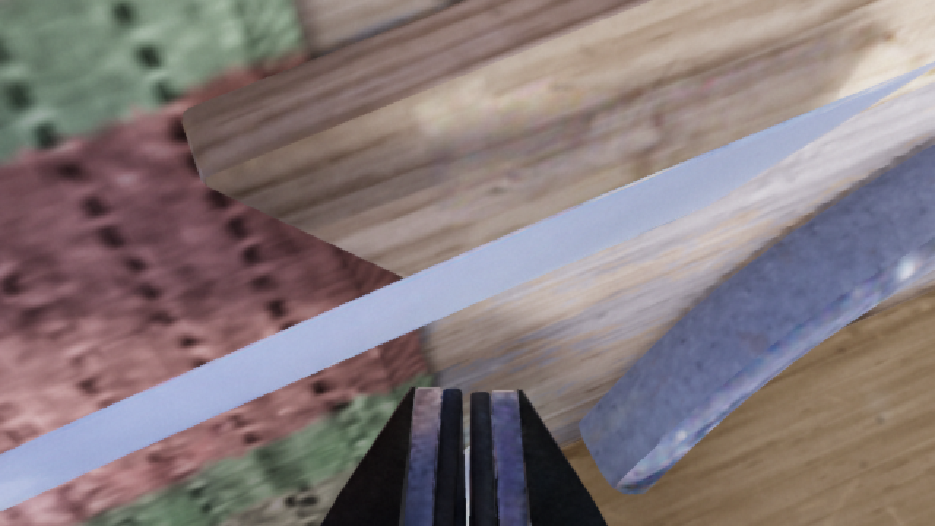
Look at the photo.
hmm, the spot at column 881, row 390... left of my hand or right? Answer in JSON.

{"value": "right"}

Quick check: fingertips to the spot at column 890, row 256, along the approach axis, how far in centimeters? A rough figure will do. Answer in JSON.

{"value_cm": 2}

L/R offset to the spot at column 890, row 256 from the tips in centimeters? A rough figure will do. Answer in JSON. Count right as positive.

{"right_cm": 5}

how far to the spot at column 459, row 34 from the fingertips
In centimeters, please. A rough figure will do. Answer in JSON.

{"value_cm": 5}

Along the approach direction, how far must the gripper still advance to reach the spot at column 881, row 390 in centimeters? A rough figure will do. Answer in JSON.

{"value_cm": 3}

